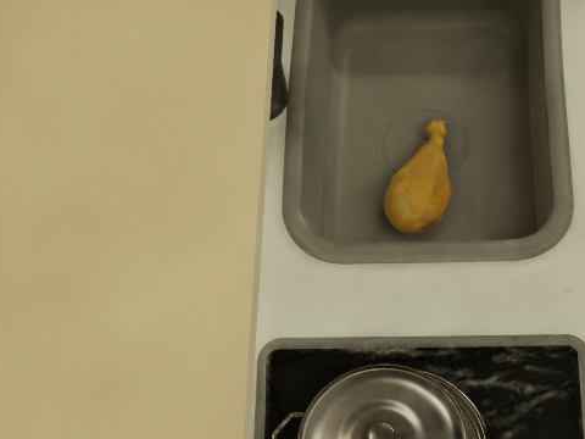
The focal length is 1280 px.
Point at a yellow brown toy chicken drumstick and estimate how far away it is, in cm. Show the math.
Location: (414, 201)
Edges: (403, 166), (451, 190)
Span in pixels = √((451 − 403)² + (190 − 166)²) = 54 px
True span ≈ 3.7 cm
Distance = focal length × true span / span in pixels = 1280 × 3.7 / 54 = 87.7 cm
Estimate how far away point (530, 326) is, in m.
0.755
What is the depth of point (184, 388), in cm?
28.9
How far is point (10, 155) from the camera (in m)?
0.323
